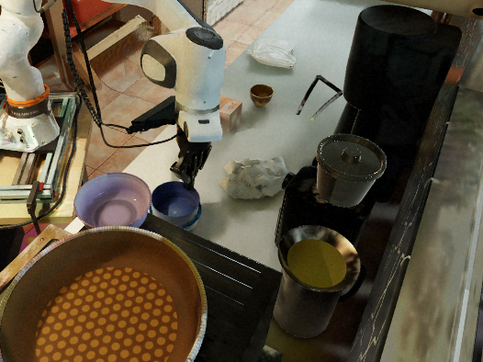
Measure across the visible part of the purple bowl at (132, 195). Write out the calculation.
Real size ≈ 11.7 cm
Opposite edges: (73, 201), (151, 198)
Size in pixels = √((151 - 73)² + (201 - 198)²) = 78 px
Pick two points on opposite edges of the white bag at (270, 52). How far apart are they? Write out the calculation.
Real size ≈ 15.7 cm
Opposite edges: (245, 51), (290, 53)
Size in pixels = √((290 - 245)² + (53 - 51)²) = 45 px
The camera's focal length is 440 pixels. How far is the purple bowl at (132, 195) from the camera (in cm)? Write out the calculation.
Depth = focal length × real size / size in pixels = 440 × 11.7 / 78 = 66.0 cm
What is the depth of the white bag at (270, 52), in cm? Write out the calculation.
Depth = focal length × real size / size in pixels = 440 × 15.7 / 45 = 153.5 cm
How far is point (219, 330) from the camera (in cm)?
55.6
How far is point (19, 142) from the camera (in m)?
1.39
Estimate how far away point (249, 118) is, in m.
1.30
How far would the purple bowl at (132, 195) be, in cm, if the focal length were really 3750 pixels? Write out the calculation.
Depth = focal length × real size / size in pixels = 3750 × 11.7 / 78 = 562.5 cm
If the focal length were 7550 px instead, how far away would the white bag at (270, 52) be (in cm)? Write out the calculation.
Depth = focal length × real size / size in pixels = 7550 × 15.7 / 45 = 2634.1 cm
